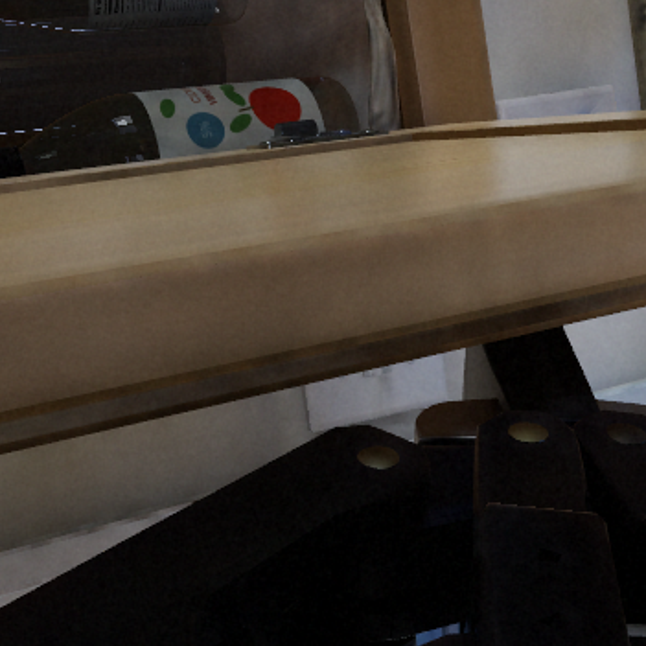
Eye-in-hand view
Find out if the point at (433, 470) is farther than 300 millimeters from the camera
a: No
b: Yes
a
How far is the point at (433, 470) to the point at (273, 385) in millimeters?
21 millimeters
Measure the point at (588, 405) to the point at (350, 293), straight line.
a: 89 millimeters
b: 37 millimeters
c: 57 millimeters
b
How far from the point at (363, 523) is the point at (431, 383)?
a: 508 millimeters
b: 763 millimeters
b
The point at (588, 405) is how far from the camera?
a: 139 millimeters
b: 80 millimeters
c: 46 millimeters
a
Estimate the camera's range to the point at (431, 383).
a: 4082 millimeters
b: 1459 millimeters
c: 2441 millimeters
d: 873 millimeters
d
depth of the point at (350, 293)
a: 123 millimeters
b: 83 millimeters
a
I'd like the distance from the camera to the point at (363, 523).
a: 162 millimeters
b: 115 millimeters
b
